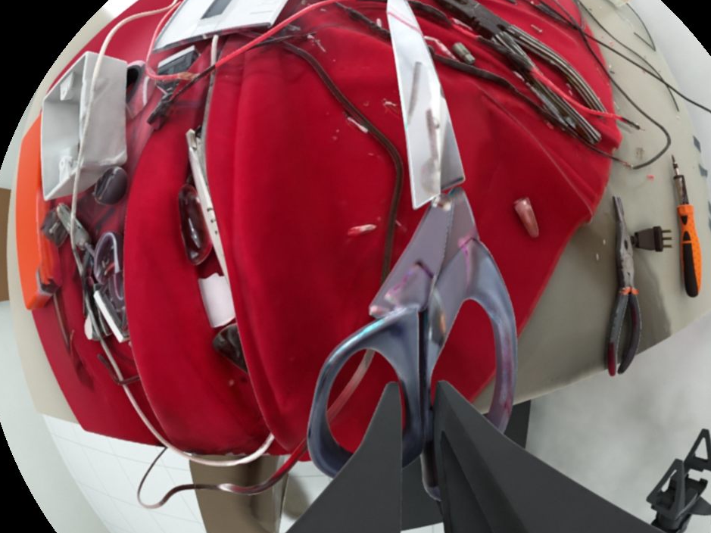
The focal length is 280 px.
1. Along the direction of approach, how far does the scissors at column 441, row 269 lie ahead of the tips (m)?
about 0.014 meters
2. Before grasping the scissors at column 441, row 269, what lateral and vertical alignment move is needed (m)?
right by 0.007 meters; up by 0.036 meters
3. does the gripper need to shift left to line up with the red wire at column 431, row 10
no
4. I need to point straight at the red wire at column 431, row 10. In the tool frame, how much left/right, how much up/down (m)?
right by 0.029 meters; up by 0.215 meters
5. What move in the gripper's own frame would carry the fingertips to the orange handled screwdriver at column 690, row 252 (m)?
right by 0.363 meters; up by 0.030 meters; forward by 0.131 meters
